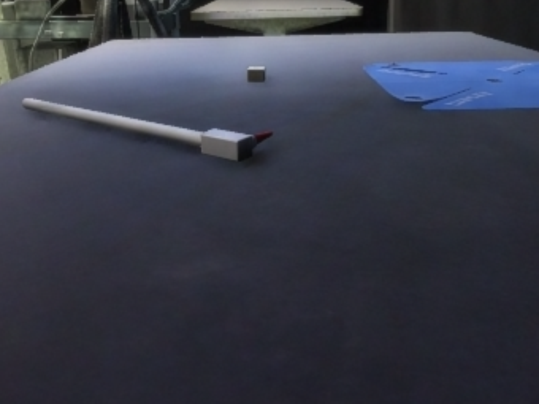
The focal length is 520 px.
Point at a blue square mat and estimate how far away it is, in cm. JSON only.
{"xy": [455, 80], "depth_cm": 47.8}
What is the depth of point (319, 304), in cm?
16.0
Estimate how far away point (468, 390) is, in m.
0.126
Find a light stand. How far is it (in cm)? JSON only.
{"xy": [113, 26], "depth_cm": 98.6}
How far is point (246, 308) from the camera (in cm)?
15.9
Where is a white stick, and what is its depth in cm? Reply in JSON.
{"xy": [238, 143], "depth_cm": 27.9}
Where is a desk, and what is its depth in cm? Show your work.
Location: (241, 11)
Opposite edges: (190, 15), (362, 15)
Apparent size = 362 − 190 = 172 px
Actual size ≈ 59.2 cm
Depth = focal length × actual size / apparent size = 520 × 59.2 / 172 = 179.0 cm
